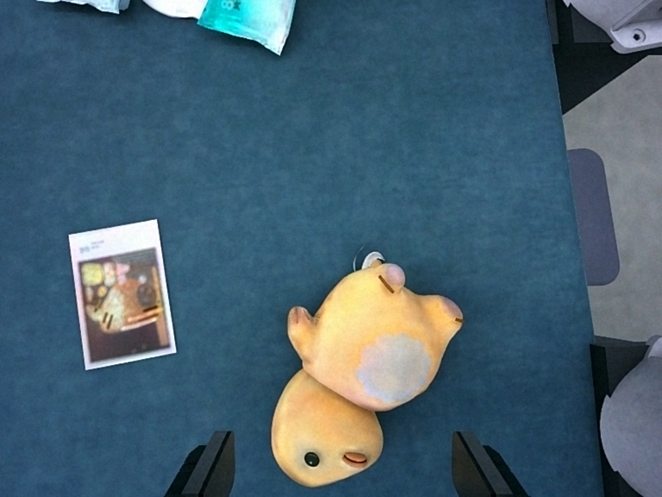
The photo places the yellow plush toy at (314, 421) at a depth of 33 centimetres.
The distance between the lens and point (301, 465) is 33 centimetres.
The photo places point (629, 461) at a depth of 38 centimetres.
The direct distance between the yellow plush toy at (314, 421) and point (629, 461) works out to 31 centimetres.
distance from point (135, 254) to point (301, 465) is roughly 26 centimetres
